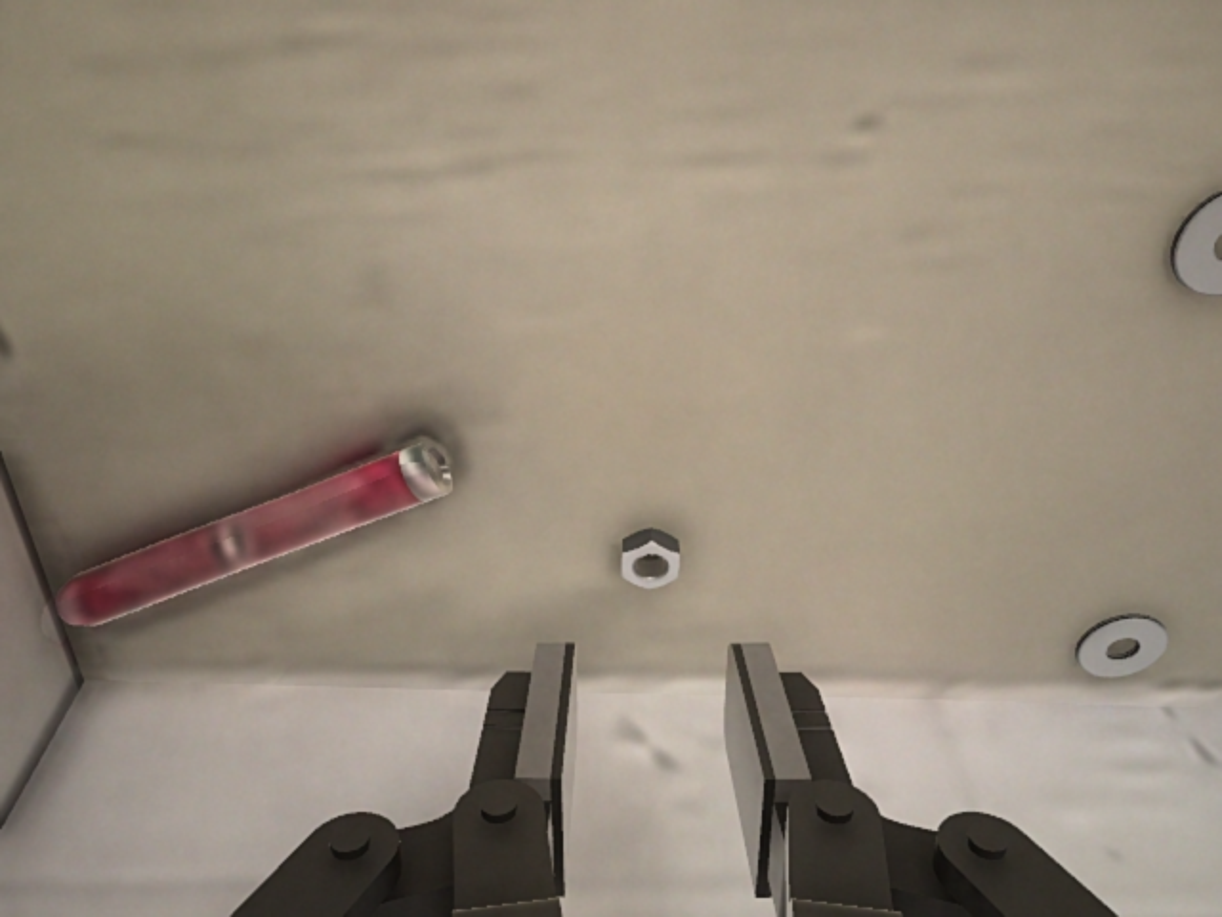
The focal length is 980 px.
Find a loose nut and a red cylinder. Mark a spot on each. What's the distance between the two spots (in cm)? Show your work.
Loose nut: pixel (642, 568), depth ≈ 21.0 cm
Red cylinder: pixel (109, 587), depth ≈ 20.4 cm
Gap in the image plane ≈ 11.1 cm
Depth gap = 21.0 - 20.4 = 0.6 cm
Distance = √(gap in the image plane² + depth gap²) = √(11.1² + 0.6²) = 11.1 cm
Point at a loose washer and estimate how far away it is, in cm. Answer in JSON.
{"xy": [1135, 661], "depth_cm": 22.9}
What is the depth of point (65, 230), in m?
0.167
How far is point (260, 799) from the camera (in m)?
0.213
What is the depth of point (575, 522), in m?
0.206
